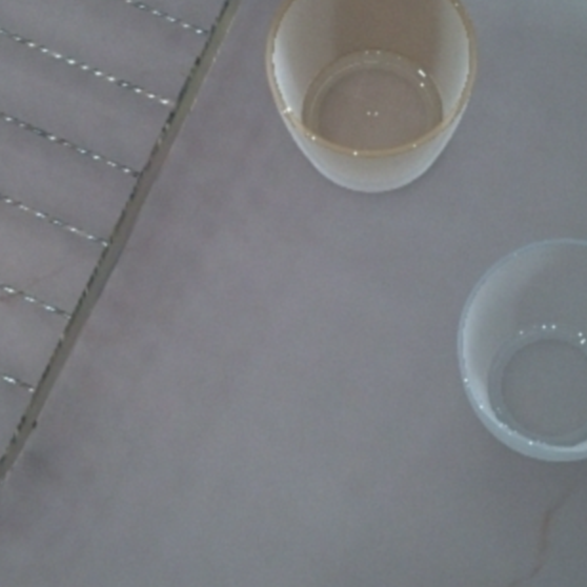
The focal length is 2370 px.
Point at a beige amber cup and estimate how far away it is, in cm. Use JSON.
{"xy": [340, 52], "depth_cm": 90.4}
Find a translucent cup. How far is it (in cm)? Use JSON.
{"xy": [557, 342], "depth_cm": 87.6}
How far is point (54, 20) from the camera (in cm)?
93.0
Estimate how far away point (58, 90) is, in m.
0.92
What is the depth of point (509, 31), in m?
0.91
